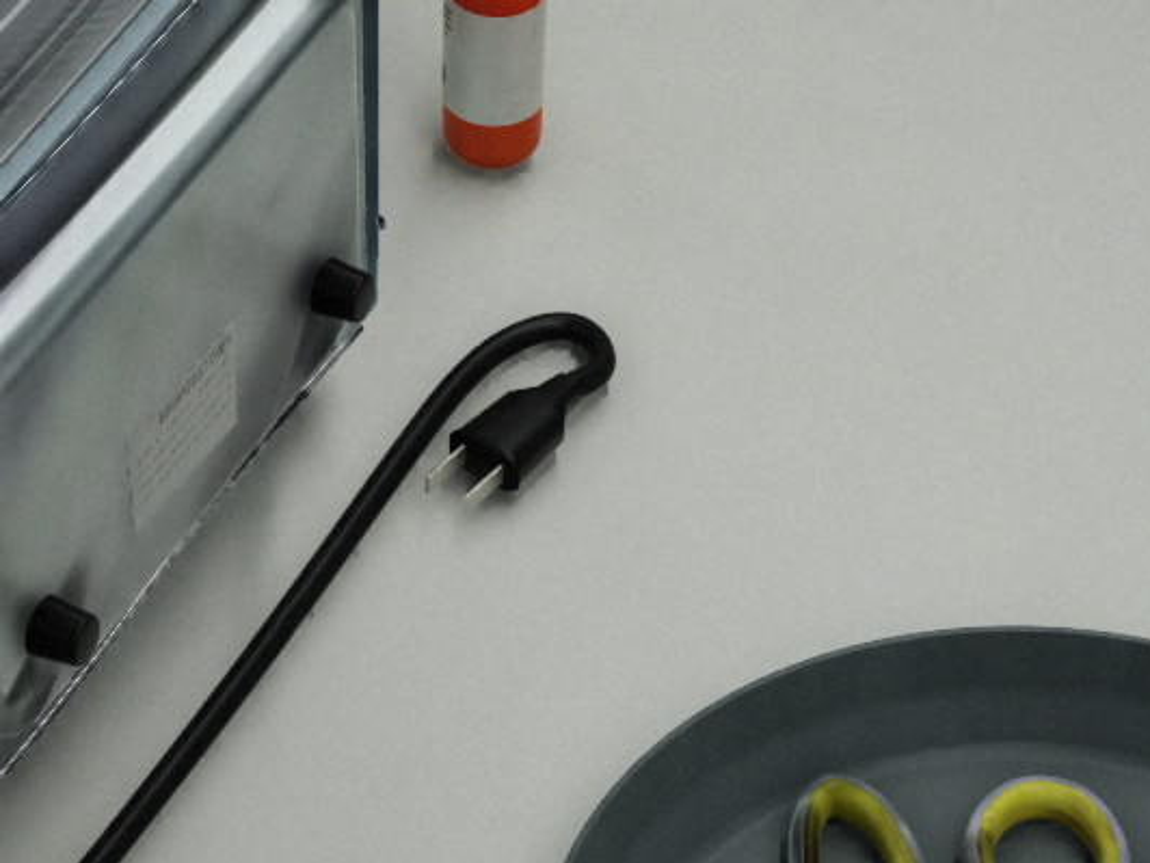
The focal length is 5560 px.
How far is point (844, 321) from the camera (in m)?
1.55
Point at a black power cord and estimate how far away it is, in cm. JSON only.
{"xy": [487, 442], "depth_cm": 148.1}
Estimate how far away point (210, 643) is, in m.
1.45
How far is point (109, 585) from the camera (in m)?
1.35
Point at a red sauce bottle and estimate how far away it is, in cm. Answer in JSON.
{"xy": [483, 122], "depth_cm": 157.1}
